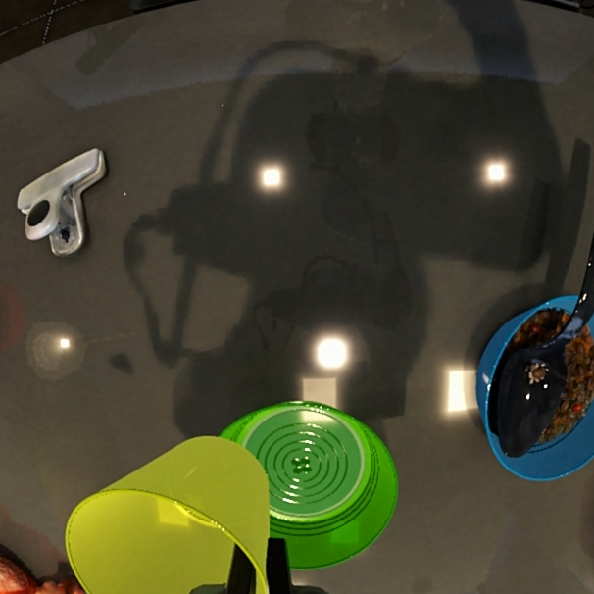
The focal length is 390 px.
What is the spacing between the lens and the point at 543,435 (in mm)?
237

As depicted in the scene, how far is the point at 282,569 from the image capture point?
10.6 centimetres

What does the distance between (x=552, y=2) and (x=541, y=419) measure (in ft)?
1.619

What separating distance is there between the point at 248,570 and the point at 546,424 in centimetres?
21.8

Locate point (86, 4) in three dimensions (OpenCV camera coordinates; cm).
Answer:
(-91.9, -131.0, 121.4)

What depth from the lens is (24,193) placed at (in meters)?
0.254

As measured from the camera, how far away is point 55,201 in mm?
228

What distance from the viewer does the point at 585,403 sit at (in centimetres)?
22.6

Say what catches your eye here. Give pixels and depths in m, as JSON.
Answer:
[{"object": "spoon", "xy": [516, 427], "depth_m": 0.224}, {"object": "blue round bowl", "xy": [579, 443], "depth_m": 0.213}]

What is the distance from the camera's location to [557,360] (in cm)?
22.3

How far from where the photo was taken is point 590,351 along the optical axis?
226 millimetres

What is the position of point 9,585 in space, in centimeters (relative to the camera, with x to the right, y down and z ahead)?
(-28.3, 30.0, 24.1)

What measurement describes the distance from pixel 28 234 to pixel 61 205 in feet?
0.145

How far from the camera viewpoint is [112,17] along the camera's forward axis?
3.953 ft
